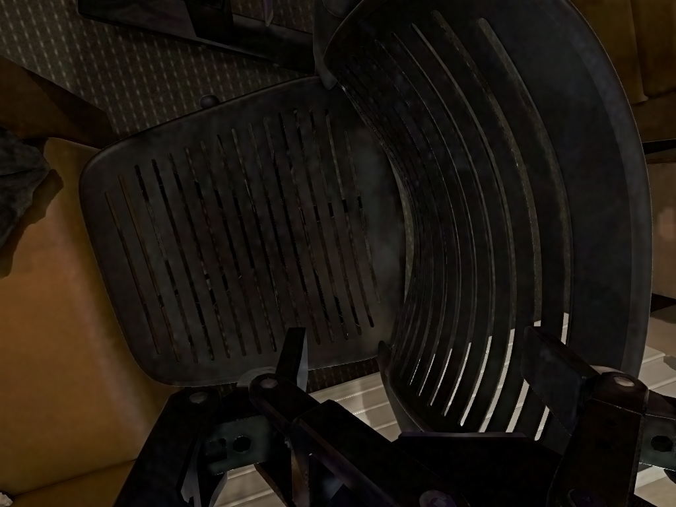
1. Which object lies further away from the lens, the black chair at (x=614, y=249) or the surface at (x=354, y=79)?
The surface at (x=354, y=79)
2. Please determine how far apart the surface at (x=223, y=124) and the black chair at (x=614, y=249) are. A rough figure will do.
52 cm
3. The surface at (x=493, y=372) — depth? A rough figure will do.
40 cm
